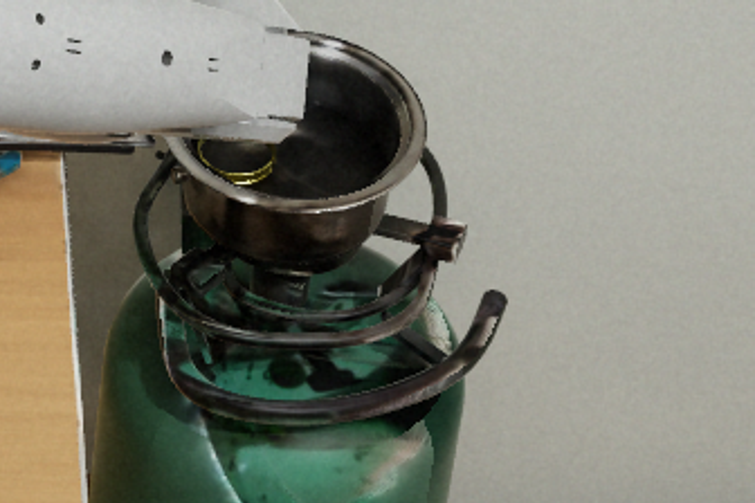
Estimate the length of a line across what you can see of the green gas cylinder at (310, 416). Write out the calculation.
True size: about 29.6 cm
Endpoints: (101, 372), (456, 448)
Size in the image = sqrt((456 - 101)^2 + (448 - 372)^2) = 363 px
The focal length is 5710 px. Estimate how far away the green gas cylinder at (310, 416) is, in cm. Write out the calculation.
Depth = focal length * true size / size in the image = 5710 * 29.6 / 363 = 465.6 cm
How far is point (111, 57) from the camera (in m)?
3.754
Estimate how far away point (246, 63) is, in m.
3.864
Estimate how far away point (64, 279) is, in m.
4.455
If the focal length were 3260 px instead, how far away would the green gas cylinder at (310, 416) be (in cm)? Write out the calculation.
Depth = focal length * true size / size in the image = 3260 * 29.6 / 363 = 265.8 cm
